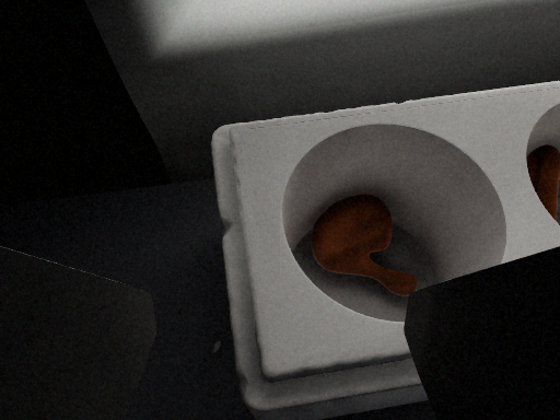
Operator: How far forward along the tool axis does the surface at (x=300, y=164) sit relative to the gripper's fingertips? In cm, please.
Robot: 12.3 cm.
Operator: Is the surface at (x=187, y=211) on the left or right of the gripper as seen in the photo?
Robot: Left.
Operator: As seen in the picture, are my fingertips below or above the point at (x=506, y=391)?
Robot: Above.
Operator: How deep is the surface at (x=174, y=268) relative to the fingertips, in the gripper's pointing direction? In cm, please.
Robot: 19.1 cm.
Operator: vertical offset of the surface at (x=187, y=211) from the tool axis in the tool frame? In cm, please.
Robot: 9.1 cm down.
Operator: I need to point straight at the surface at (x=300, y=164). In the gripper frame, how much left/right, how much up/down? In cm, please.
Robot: 1.0 cm right; 1.2 cm down.
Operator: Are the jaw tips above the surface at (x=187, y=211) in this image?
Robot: No.
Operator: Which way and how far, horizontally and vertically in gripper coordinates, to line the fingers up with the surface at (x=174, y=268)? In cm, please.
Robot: 7.5 cm left; 11.7 cm down.
